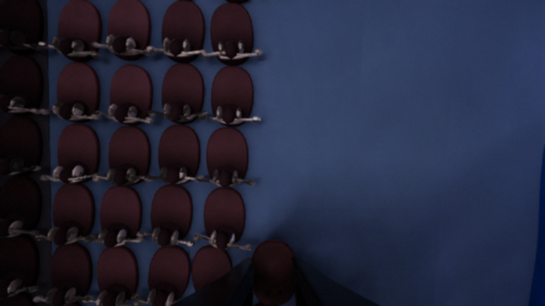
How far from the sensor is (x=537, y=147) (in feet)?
0.386

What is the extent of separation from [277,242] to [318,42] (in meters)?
0.116

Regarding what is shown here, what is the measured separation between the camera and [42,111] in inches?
4.39

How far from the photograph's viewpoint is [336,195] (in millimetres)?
119

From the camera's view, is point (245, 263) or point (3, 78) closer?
point (245, 263)

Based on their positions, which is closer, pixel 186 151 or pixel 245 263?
pixel 245 263

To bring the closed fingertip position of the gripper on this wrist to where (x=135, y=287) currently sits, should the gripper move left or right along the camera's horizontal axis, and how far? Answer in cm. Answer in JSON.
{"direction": "left", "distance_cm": 8.5}

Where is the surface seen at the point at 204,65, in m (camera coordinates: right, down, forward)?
(-0.041, -0.052, 0.117)

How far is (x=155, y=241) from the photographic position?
114mm

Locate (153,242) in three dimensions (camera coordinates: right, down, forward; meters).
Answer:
(-0.074, 0.056, 0.121)

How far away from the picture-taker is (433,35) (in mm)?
116

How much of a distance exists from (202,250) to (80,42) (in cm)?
13.8

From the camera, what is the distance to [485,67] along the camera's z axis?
0.381 feet

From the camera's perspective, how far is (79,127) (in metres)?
0.117

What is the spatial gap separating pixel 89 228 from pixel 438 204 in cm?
21.3

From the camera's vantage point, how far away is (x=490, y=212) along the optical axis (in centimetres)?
11.9

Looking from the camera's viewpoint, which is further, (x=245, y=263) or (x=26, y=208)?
(x=26, y=208)

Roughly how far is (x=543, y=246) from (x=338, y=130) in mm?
140

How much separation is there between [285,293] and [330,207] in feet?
0.171

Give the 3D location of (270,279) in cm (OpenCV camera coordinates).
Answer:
(-0.1, 6.5, 10.1)

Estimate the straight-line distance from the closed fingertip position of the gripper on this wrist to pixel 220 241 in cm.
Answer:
3.3

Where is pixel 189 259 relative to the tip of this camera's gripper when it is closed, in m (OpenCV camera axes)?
(-0.052, 0.004, 0.016)

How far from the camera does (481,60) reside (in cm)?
11.6

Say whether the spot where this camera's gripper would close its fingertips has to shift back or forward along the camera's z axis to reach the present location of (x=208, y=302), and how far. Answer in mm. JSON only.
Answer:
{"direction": "back", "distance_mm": 52}

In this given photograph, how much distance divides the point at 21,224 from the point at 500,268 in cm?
28.9
